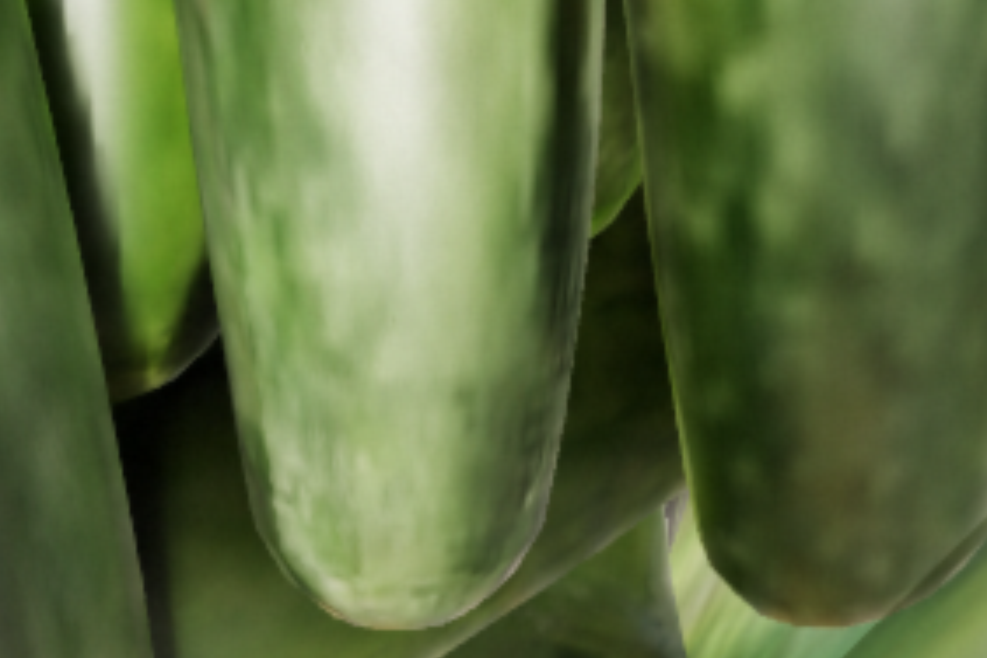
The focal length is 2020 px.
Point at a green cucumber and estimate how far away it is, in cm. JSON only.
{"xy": [358, 127], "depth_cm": 14.4}
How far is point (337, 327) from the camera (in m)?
0.153
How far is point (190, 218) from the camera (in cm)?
17.1
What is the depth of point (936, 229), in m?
0.147
